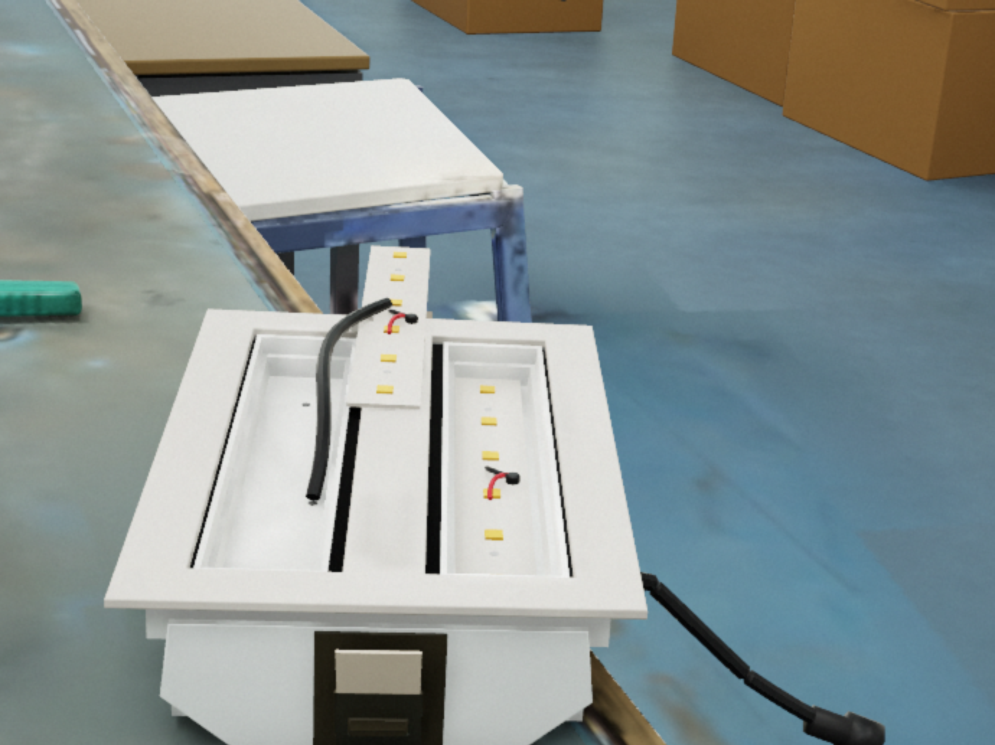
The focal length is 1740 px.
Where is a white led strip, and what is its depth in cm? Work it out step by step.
Location: (394, 384)
Opposite edges: (359, 325), (425, 329)
Span in pixels = √((425 − 359)² + (329 − 325)²) = 66 px
Real span ≈ 1.7 cm
Depth = focal length × real span / span in pixels = 1740 × 1.7 / 66 = 44.8 cm
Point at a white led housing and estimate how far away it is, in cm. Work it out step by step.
Location: (280, 605)
Opposite edges: (128, 529), (632, 535)
Span in pixels = √((632 − 128)² + (535 − 529)²) = 504 px
Real span ≈ 10.4 cm
Depth = focal length × real span / span in pixels = 1740 × 10.4 / 504 = 35.9 cm
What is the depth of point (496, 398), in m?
0.453
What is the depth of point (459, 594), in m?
0.342
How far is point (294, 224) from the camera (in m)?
1.477
